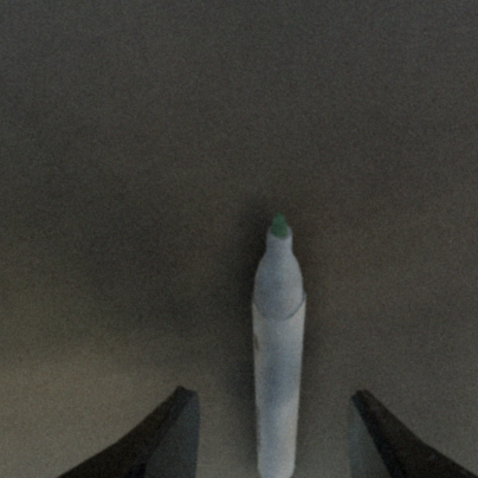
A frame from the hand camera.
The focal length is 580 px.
Aligning the TCP with point (169, 334) requires a shift to the left.
The fingertips would draw level with point (169, 334) after a forward move of 0.6 inches.
